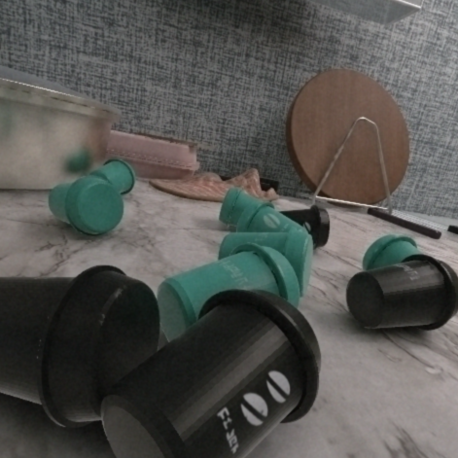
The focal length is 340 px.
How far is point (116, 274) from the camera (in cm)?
7.7
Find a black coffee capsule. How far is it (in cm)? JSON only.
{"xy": [242, 350], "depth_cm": 6.6}
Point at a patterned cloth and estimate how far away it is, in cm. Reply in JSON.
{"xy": [208, 187], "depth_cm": 47.1}
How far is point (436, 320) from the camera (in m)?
0.152
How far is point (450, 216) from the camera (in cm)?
83.7
